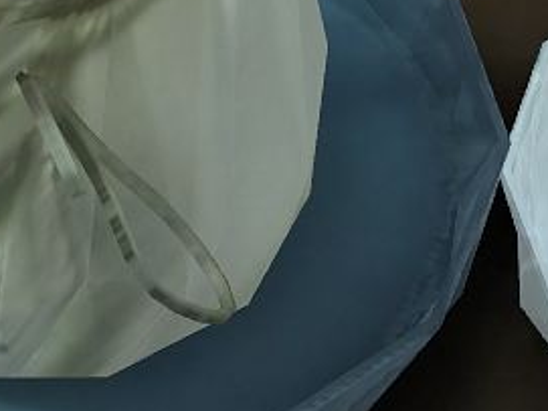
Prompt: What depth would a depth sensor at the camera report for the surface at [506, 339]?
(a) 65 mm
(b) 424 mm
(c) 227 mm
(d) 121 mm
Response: c

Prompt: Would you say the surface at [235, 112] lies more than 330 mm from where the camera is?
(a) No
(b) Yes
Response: a

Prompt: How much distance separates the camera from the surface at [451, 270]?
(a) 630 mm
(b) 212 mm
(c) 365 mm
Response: b

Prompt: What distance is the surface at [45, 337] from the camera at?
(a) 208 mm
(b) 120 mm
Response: a

